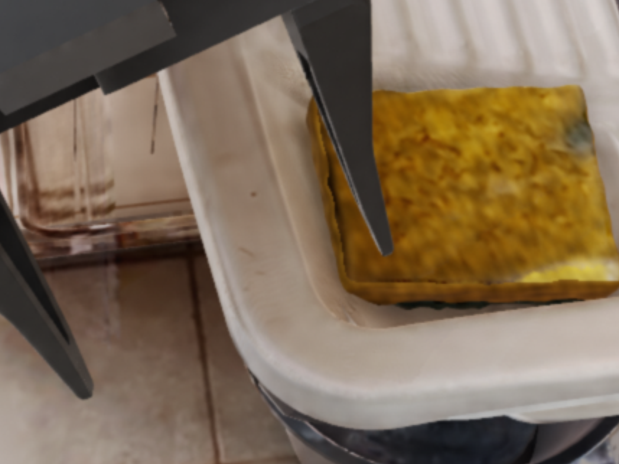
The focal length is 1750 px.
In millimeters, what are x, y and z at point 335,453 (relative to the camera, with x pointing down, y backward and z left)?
(167, -1315, -20)

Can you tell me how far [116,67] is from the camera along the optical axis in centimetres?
43.7

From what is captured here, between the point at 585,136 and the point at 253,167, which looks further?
the point at 585,136

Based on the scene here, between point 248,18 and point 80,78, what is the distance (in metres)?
0.066

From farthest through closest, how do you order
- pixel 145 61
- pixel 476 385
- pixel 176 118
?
pixel 176 118 > pixel 476 385 > pixel 145 61

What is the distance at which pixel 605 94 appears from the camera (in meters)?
0.655

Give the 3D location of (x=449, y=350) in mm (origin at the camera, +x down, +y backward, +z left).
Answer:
(36, -532, -43)

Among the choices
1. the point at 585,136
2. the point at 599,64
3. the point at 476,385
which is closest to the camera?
the point at 476,385

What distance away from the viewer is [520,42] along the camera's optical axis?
640 millimetres

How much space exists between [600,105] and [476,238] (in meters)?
0.099

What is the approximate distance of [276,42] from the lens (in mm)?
591

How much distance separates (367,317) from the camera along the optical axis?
574 millimetres

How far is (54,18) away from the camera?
365mm

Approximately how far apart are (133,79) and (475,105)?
0.654 ft

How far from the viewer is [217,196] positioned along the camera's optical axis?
1.820ft

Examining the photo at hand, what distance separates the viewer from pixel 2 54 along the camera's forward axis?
364 mm

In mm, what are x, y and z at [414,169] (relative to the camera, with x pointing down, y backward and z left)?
(-21, -592, -36)

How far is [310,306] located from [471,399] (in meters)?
0.057

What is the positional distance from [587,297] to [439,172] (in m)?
0.066

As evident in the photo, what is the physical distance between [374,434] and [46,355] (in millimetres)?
1016

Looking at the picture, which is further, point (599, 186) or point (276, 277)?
point (599, 186)

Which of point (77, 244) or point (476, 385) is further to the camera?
point (77, 244)

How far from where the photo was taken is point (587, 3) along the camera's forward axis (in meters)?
0.672
